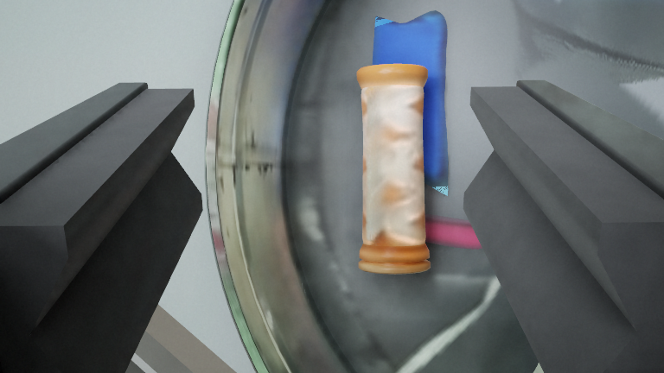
depth at the spot at pixel (568, 269) ... 2.9 in
the spot at pixel (622, 85) camera distance ... 7.1 in
the spot at pixel (602, 68) distance from the spot at pixel (622, 85) ... 0.3 in
the spot at pixel (60, 55) camera range ... 9.0 in
depth at the spot at pixel (420, 156) ... 7.1 in
point-to-point distance the spot at pixel (568, 269)–the spot at pixel (582, 29) ... 5.1 in
3D distance between the spot at pixel (60, 55) and the spot at pixel (398, 227) ... 5.3 in
